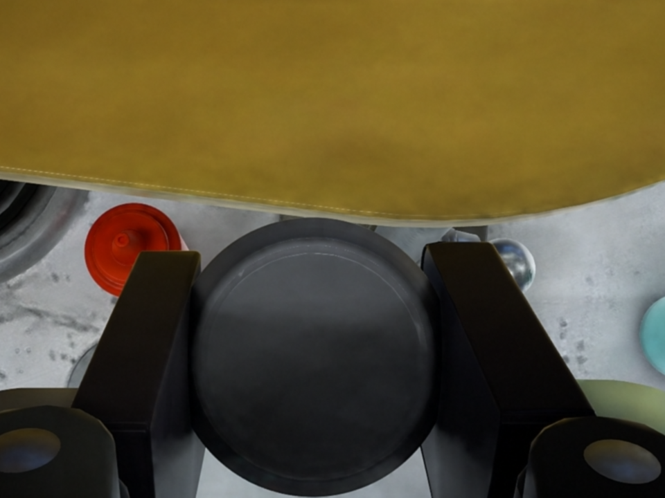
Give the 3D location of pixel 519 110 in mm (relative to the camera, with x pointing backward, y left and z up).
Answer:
(-172, -34, 25)

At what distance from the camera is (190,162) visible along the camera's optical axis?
0.168 meters

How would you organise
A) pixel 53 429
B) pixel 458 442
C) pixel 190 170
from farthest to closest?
pixel 190 170
pixel 458 442
pixel 53 429

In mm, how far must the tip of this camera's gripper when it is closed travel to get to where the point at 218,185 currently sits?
67

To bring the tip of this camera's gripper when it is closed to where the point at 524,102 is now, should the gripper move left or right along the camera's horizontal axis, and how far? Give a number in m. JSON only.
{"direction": "right", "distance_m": 0.038}

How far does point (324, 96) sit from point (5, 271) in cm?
26.8

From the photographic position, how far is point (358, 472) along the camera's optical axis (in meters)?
0.089

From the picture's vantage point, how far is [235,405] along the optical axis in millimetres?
89

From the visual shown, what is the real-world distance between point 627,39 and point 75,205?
28.4cm

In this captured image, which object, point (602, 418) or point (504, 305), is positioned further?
point (504, 305)

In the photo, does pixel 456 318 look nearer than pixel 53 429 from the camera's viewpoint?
No

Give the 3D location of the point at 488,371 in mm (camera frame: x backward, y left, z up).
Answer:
(-75, -12, -10)

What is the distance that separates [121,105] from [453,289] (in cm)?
9.9

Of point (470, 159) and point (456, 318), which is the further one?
point (470, 159)

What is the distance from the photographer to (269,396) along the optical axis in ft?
0.293

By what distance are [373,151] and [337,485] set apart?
90 millimetres

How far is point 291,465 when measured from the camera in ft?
0.292

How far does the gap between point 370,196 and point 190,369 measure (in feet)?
0.279

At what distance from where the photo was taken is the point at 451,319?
0.087 metres

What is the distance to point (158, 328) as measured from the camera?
0.270 ft

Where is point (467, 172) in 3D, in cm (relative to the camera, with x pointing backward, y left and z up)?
(-17.0, -2.4, 1.4)

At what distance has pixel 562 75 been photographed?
17.4cm

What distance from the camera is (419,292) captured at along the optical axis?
0.090 meters

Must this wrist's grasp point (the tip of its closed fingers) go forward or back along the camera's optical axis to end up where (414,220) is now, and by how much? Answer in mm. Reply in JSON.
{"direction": "forward", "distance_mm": 62}

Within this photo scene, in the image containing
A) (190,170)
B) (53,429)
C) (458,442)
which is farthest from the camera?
(190,170)

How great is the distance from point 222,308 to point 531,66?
105 millimetres

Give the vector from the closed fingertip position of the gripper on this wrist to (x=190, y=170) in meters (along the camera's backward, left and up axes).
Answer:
(-0.060, 0.023, 0.025)
